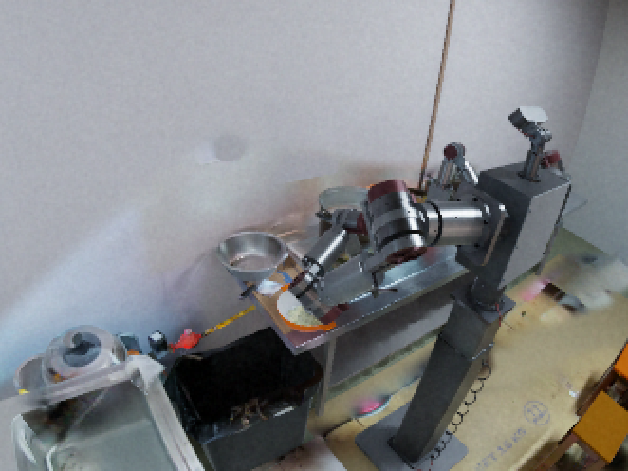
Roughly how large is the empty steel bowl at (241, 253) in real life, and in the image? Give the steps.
Physical size ≈ 25.9 cm
Opposite edges: (218, 257), (286, 257)
Apparent size = 286 − 218 = 68 px
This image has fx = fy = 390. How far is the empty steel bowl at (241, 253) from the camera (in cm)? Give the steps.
Depth = focal length × physical size / apparent size = 390 × 25.9 / 68 = 148.5 cm
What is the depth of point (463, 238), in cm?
84.6
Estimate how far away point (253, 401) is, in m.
1.290
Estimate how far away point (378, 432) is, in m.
1.745
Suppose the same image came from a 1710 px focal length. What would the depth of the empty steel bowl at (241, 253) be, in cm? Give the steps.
Depth = focal length × physical size / apparent size = 1710 × 25.9 / 68 = 651.3 cm
